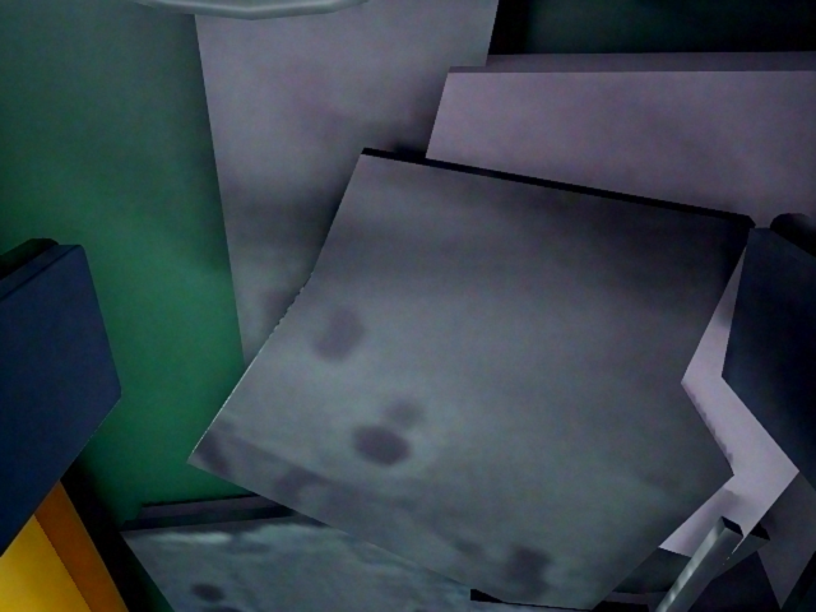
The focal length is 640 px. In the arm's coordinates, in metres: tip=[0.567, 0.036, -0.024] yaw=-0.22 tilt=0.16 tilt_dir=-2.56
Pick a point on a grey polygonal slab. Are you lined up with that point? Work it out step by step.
Grey polygonal slab: at (561, 448)
Spot straight below the gripper: (422, 272)
Offset right in the picture ≈ 0.021 m
Offset up in the picture ≈ -0.031 m
Picture right, in the arm's axes = (cos(yaw), sin(yaw)) = (cos(-0.22), sin(-0.22)) = (0.976, -0.218)
Picture up, in the arm's axes = (-sin(yaw), cos(yaw)) = (0.218, 0.976)
Move = offset right × picture right + offset up × picture up = 0.021 × (0.976, -0.218) + (-0.031) × (0.218, 0.976) = (0.014, -0.035) m
Target = tip + move = (0.567, 0.036) + (0.014, -0.035) = (0.581, 0.001) m
Length of the move = √(0.014² + (-0.035)²) = 0.038 m
Lined up (within 0.02 m)? 0.038 ≥ 0.02, so no
